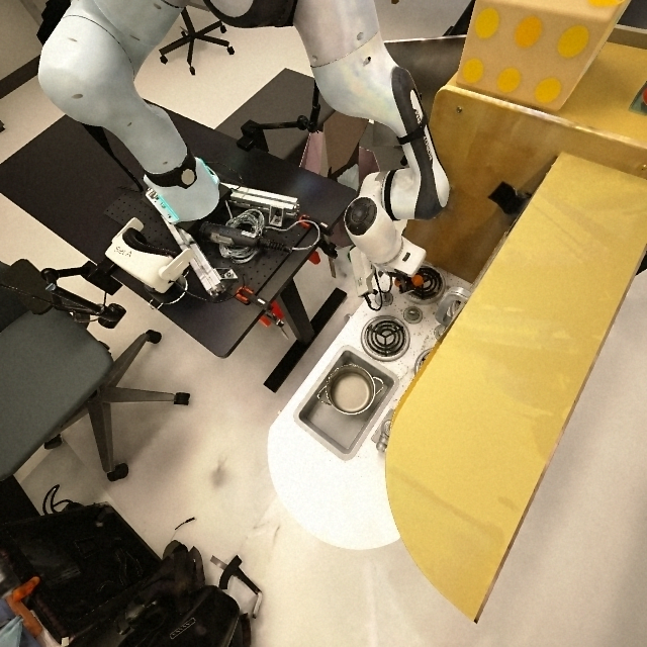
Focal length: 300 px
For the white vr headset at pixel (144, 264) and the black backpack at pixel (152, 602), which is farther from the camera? the black backpack
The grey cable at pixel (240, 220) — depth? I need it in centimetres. 83.1 cm
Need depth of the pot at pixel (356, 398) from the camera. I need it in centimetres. 84.3 cm
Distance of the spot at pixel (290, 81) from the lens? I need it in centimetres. 188.1 cm
